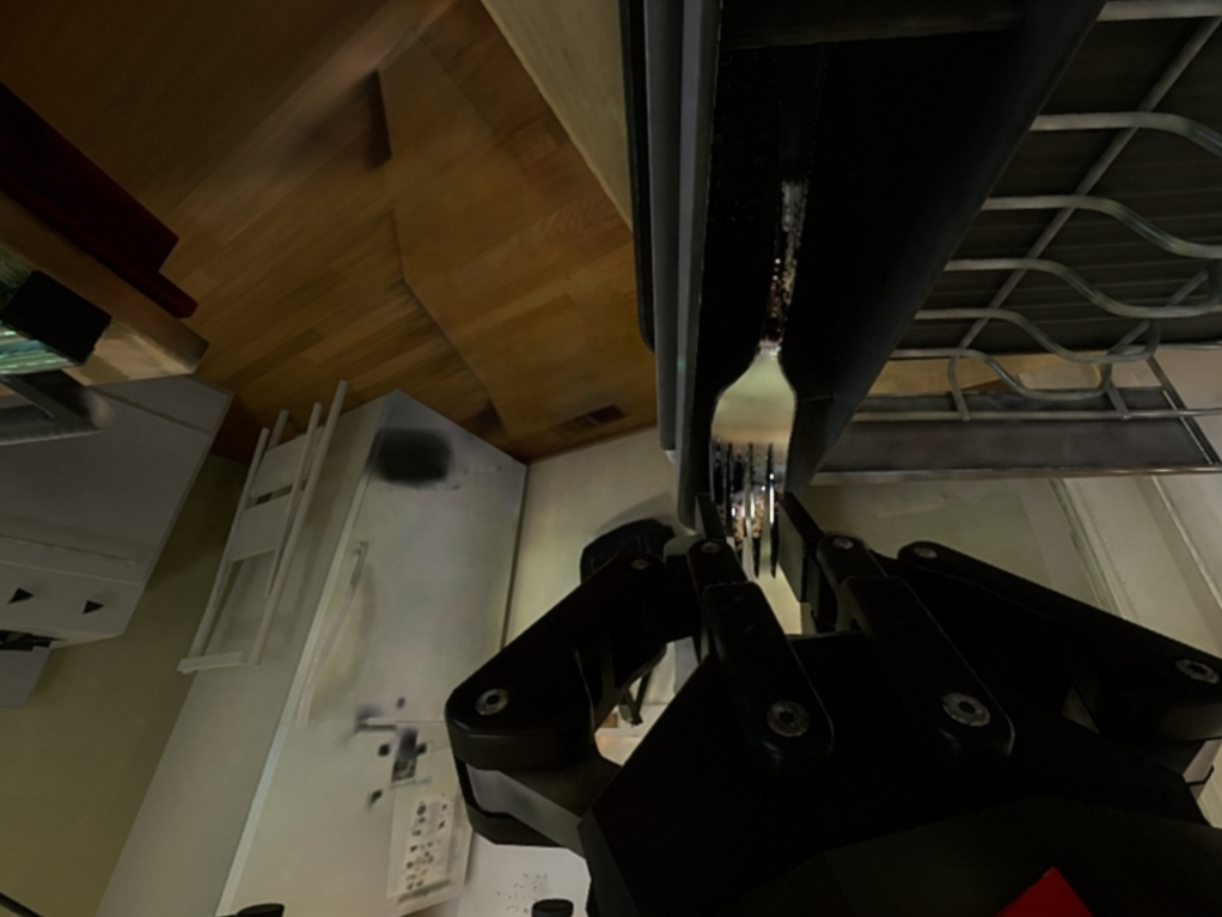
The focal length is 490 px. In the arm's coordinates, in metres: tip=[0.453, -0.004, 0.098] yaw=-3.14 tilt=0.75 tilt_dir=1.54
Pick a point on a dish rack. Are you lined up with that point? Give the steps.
Dish rack: at (1137, 427)
Spot straight below the gripper: (725, 328)
Error right in the picture ≈ 0.247 m
Error up in the picture ≈ -0.080 m
Picture right, in the arm's axes = (cos(yaw), sin(yaw)) = (cos(-3.14), sin(-3.14)) = (-1.000, -0.002)
Picture up, in the arm's axes = (-sin(yaw), cos(yaw)) = (0.002, -1.000)
Move = error right × picture right + error up × picture up = 0.247 × (-1.000, -0.002) + (-0.080) × (0.002, -1.000) = (-0.247, 0.080) m
New position = tip + move = (0.453, -0.004) + (-0.247, 0.080) = (0.206, 0.076) m
Distance to move = √((-0.247)² + 0.080²) = 0.260 m
Lined up (within 0.02 m)? 0.260 ≥ 0.02, so no
